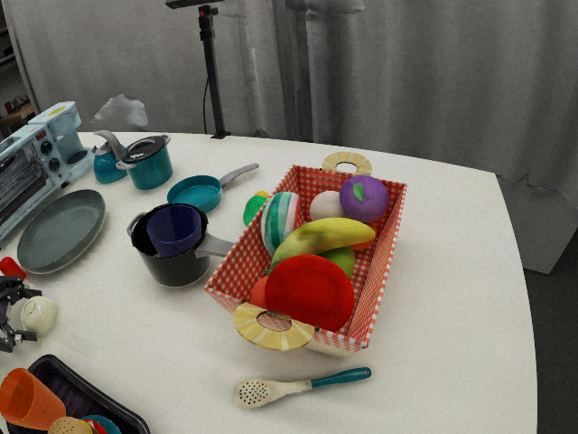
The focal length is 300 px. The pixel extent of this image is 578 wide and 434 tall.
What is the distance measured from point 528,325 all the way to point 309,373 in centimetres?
32.9

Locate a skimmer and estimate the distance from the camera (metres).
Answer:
(357, 373), 0.308 metres

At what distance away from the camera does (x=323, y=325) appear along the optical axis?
1.089 feet

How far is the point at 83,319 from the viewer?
0.385 m

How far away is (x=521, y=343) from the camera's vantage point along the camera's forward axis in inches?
11.87

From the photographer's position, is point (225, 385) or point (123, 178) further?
point (123, 178)

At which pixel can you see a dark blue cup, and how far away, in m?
(178, 233), 0.439 m

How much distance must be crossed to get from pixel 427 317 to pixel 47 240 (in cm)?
76.3

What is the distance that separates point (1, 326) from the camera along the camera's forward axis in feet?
1.028

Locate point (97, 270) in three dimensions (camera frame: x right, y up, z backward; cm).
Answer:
(-34.9, -9.8, -46.3)

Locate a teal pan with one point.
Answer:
(193, 193)

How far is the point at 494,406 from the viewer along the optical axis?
250 mm

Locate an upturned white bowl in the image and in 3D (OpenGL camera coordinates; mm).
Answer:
[37, 318], at (-414, -167, -348)

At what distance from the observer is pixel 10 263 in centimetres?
41.5

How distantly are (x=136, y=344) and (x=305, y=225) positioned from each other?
0.953 feet

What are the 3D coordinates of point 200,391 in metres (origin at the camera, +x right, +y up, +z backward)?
(-0.108, -0.212, -0.309)

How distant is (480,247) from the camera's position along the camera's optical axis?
1.441 feet

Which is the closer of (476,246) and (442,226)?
(476,246)

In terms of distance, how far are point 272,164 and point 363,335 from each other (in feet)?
1.582

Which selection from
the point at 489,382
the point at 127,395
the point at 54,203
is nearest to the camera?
the point at 489,382

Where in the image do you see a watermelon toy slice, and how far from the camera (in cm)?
[275, 218], 37.9 cm

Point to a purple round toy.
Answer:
(367, 198)

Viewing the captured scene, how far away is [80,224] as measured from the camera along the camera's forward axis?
55.3 centimetres
